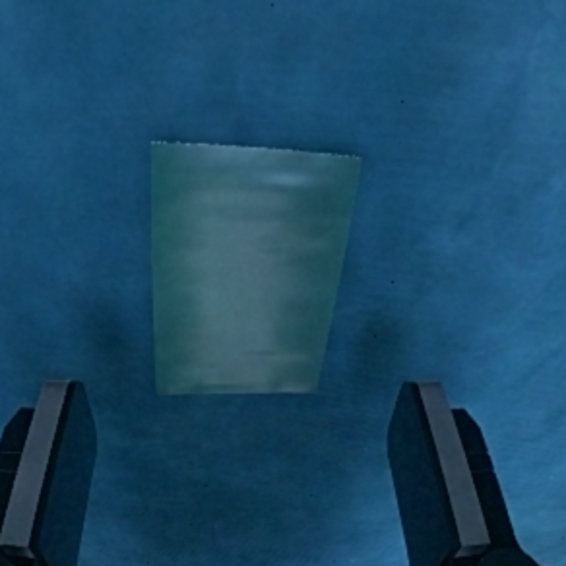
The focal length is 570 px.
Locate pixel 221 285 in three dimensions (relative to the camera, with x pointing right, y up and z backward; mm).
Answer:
(-15, -1, -141)

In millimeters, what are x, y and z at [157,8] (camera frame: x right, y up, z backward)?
(-23, 53, -100)

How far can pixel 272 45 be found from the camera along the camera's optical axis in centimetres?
10.6

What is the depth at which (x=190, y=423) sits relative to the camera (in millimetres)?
176

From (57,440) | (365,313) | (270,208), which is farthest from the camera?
(365,313)

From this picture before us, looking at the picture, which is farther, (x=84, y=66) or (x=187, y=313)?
(x=187, y=313)

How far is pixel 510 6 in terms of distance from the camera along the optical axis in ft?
0.333

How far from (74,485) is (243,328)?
2.59 inches

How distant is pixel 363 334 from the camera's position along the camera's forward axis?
0.509ft

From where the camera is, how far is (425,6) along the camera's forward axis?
0.102 metres

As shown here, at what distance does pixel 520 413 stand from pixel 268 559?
134 millimetres

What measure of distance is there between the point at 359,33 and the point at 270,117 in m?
0.025

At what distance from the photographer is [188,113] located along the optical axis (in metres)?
0.114

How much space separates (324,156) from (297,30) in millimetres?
28

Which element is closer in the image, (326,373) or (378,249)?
(378,249)

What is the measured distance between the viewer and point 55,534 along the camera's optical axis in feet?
0.270

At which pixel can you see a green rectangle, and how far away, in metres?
(260, 332), 0.151 metres

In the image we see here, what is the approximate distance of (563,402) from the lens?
0.179 metres
